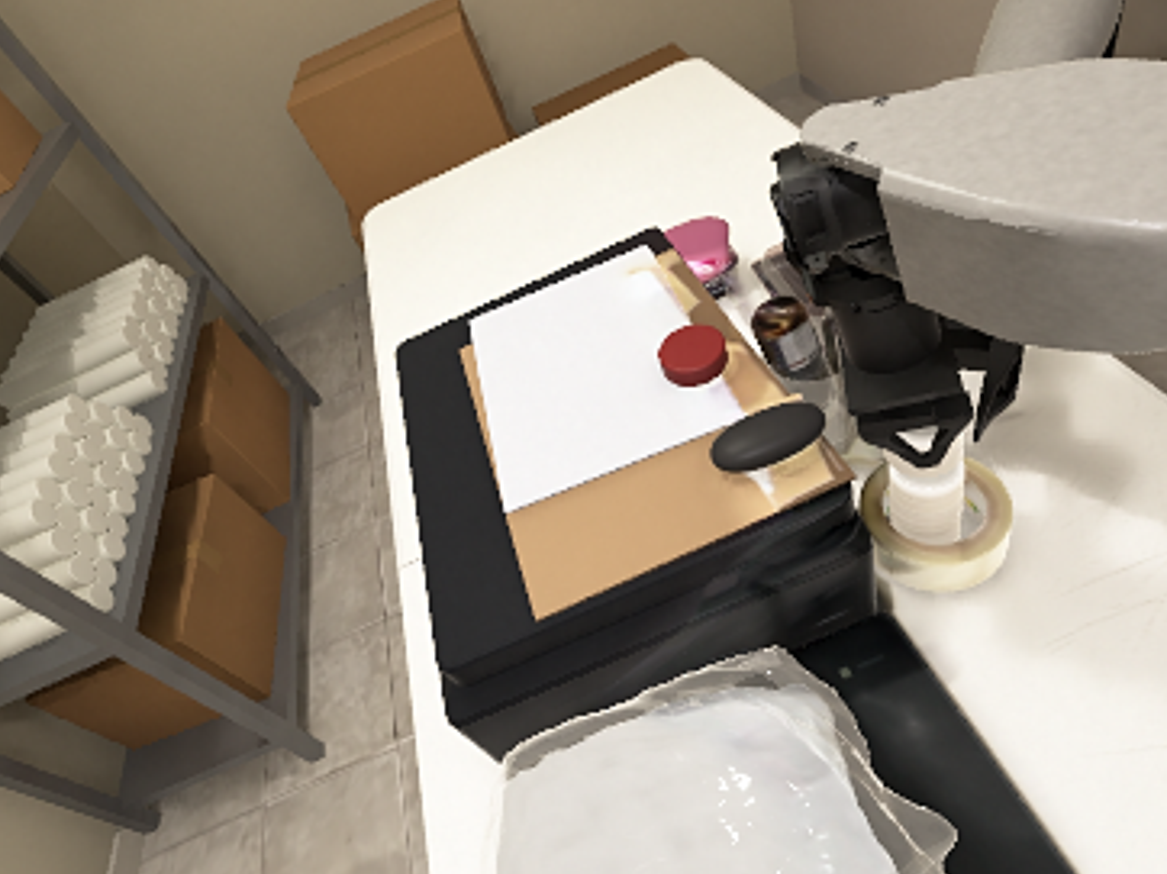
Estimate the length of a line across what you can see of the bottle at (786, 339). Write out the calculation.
True size ≈ 7.9 cm
Endpoints: (770, 297), (803, 380)
Size in pixels = √((803 − 770)² + (380 − 297)²) = 89 px
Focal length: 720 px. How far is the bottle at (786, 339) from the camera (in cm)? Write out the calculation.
Distance from the camera = focal length × true size / size in pixels = 720 × 7.9 / 89 = 63.9 cm
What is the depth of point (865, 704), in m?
0.534
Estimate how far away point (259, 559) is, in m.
1.691
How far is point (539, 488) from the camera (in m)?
0.592
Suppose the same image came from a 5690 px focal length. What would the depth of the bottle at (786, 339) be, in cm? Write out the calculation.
Distance from the camera = focal length × true size / size in pixels = 5690 × 7.9 / 89 = 505.1 cm
